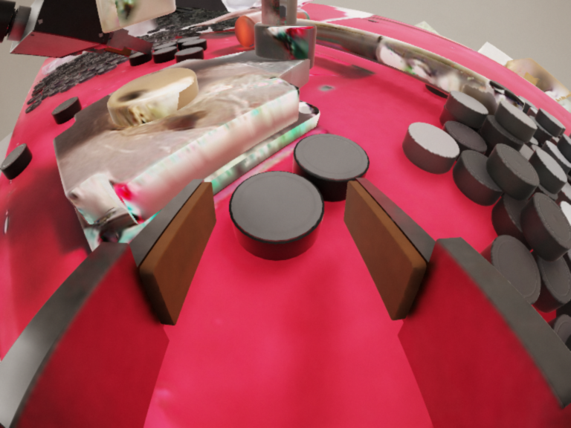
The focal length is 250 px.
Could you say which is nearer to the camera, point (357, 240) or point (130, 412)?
point (130, 412)

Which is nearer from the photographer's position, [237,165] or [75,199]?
[75,199]

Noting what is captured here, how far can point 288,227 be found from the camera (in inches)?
3.26

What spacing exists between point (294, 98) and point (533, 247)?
0.140 metres

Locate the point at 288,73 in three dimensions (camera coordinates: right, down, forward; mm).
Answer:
(2, -85, 136)

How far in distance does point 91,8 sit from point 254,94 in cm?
20.6

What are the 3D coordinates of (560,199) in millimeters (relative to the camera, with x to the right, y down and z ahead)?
(216, -11, 109)

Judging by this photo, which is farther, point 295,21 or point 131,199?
point 295,21

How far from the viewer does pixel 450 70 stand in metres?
0.152

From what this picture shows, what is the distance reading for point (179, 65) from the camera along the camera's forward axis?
0.148m

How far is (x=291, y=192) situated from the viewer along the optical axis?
9.3 cm

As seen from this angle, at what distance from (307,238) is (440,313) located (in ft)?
0.177

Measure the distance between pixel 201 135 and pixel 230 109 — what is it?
21mm

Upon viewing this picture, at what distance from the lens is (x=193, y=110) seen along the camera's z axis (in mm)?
101

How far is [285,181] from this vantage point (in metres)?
0.096

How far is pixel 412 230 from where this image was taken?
4.9cm

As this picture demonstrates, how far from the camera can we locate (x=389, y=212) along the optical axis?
57 mm
